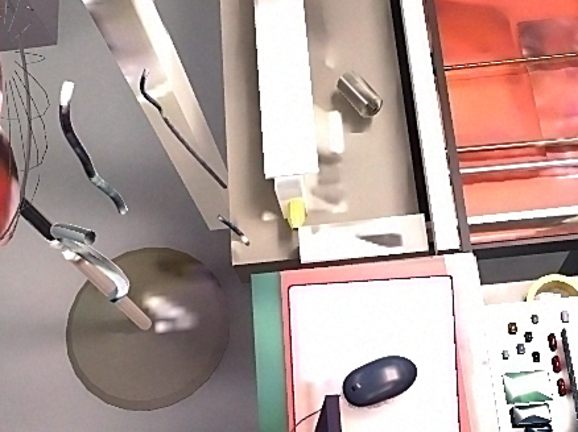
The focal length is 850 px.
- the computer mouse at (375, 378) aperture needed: 0.2 ft
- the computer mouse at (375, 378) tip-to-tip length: 0.4 ft
